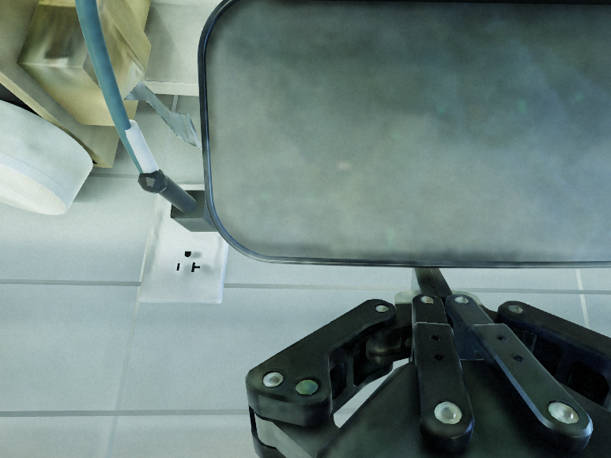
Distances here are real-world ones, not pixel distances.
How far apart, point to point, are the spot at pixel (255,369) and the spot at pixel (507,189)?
around 0.128 metres
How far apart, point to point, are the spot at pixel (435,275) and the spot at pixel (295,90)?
around 0.103 metres
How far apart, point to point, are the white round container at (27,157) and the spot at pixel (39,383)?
around 0.172 metres
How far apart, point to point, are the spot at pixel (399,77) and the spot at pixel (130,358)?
around 0.289 metres
